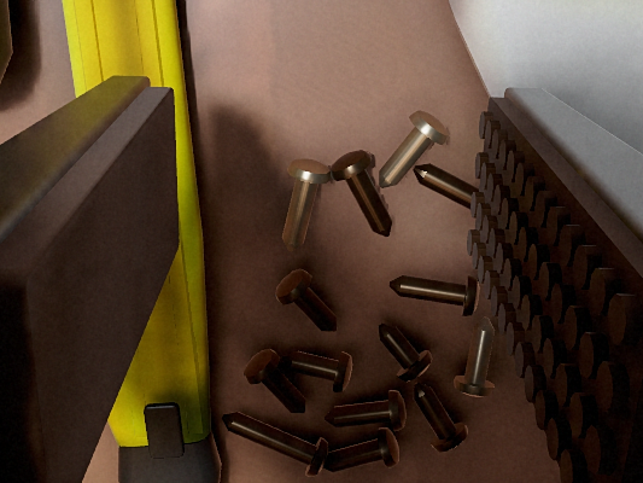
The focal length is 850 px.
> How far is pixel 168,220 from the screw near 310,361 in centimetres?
4.9
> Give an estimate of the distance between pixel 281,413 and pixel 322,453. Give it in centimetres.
1.0
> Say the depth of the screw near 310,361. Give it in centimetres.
13.7
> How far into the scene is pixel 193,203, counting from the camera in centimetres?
12.7
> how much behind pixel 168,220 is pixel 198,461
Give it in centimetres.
4.1
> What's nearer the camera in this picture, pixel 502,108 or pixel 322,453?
pixel 502,108
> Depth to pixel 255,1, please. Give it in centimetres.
12.6
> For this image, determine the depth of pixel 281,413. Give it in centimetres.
14.4
